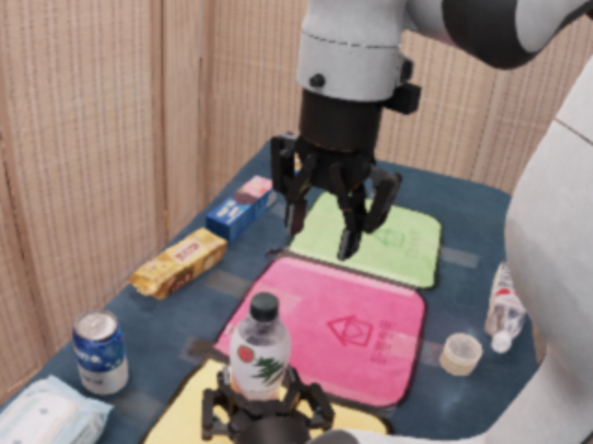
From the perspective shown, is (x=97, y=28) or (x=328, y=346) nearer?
(x=328, y=346)

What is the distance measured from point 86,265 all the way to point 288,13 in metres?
1.04

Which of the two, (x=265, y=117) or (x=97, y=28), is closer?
(x=97, y=28)

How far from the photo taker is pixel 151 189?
1440mm

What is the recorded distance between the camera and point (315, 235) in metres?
1.00

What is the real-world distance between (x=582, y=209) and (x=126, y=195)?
1340mm

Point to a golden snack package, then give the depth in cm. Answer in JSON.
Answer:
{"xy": [197, 254], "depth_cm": 83.3}

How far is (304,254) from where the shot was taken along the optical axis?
37.08 inches

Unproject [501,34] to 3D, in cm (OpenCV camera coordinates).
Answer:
(15.3, -13.1, 32.4)

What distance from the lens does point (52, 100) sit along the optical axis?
1.05 meters

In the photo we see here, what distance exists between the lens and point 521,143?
4.890 ft

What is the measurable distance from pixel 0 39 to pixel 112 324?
28.00 inches

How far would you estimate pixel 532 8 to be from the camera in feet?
1.02

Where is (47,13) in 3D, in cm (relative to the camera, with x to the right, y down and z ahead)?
(-54.9, -45.8, 93.2)

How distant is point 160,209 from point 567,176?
4.647 feet

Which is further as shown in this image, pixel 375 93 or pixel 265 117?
pixel 265 117

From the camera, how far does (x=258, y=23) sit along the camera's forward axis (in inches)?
63.20

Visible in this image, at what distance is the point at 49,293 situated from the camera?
1279 mm
